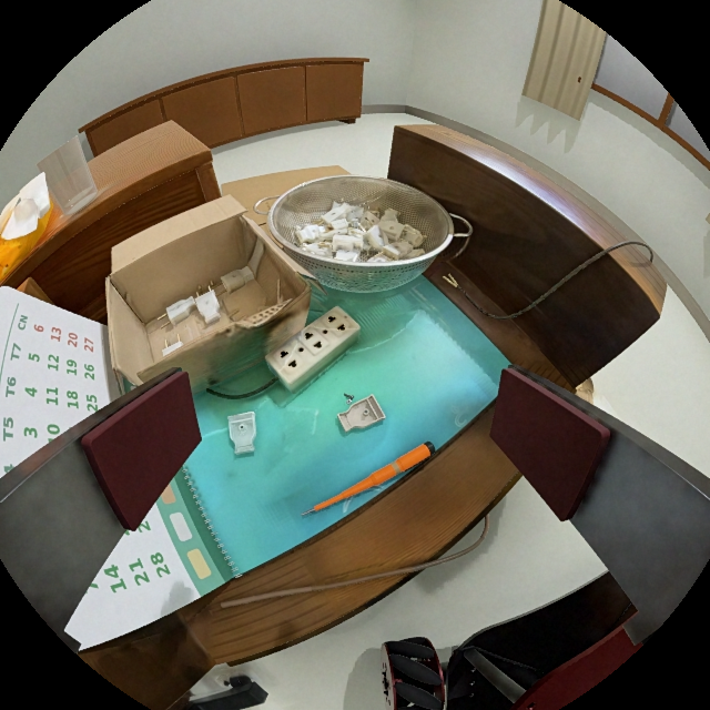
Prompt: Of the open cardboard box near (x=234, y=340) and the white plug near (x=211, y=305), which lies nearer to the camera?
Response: the open cardboard box

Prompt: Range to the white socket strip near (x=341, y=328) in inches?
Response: 11.9 inches

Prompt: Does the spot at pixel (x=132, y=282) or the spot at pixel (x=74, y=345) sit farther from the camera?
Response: the spot at pixel (x=132, y=282)

